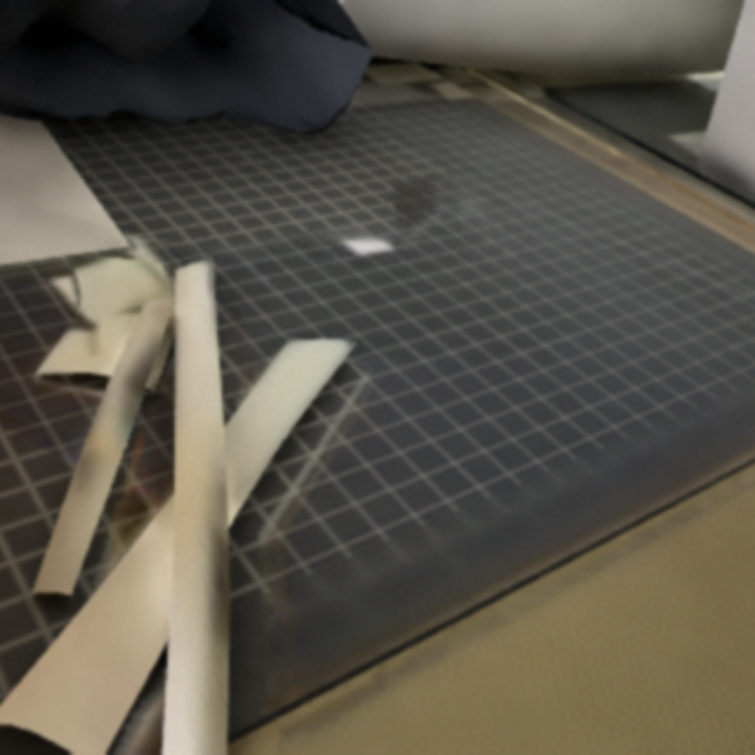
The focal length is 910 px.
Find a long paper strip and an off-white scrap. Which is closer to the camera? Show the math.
Long paper strip: at (194, 673), depth ≈ 16.4 cm
Off-white scrap: at (102, 303), depth ≈ 26.1 cm
Comparison: 16.4 < 26.1
Closer to the camera: long paper strip
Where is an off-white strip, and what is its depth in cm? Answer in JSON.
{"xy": [62, 685], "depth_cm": 16.0}
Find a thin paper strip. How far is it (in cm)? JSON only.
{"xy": [121, 418], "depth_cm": 21.8}
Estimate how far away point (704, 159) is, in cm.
43.0
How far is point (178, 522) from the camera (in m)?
0.19
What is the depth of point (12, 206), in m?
0.30
